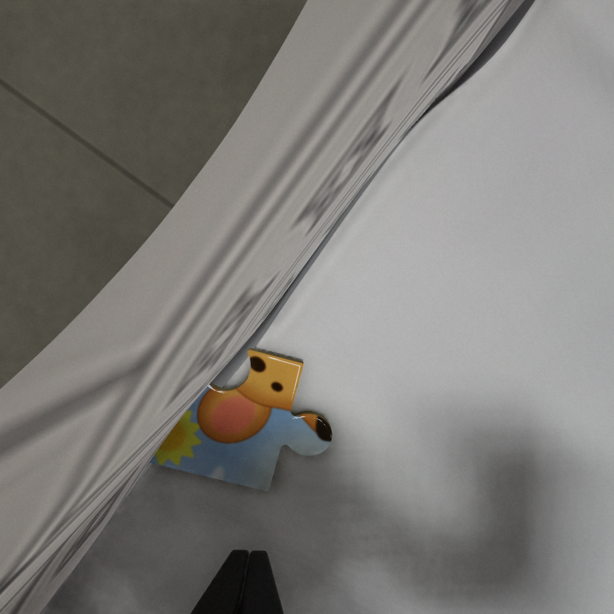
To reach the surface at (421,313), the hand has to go right.
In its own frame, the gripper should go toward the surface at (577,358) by 0.09 m right and 0.03 m up.
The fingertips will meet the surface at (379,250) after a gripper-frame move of 0.03 m right, 0.06 m up and 0.05 m forward.
